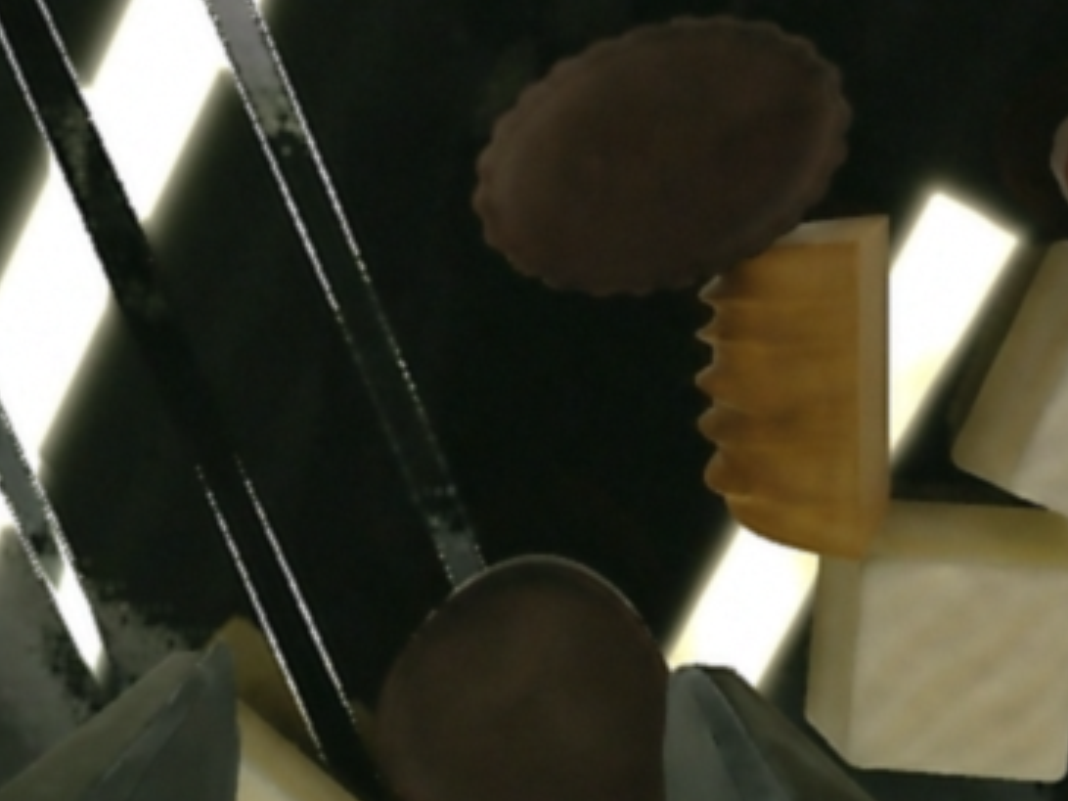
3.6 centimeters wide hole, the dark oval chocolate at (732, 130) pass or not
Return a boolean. true
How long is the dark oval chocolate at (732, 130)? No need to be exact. about 4 centimeters
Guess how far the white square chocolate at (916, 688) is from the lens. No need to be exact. about 17 centimeters
